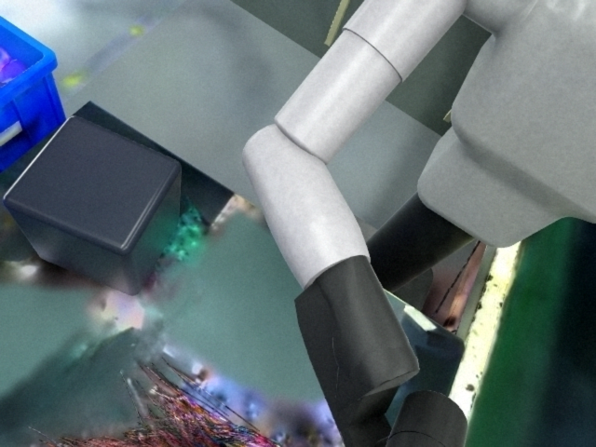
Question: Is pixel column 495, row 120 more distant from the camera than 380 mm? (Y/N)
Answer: Y

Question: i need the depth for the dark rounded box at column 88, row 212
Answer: Approximately 522 mm.

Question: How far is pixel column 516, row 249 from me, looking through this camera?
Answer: It's roughly 910 mm from the lens.

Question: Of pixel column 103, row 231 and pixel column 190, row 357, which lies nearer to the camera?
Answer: Pixel column 103, row 231 sits closer.

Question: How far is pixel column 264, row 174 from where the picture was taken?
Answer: About 480 mm from the camera.

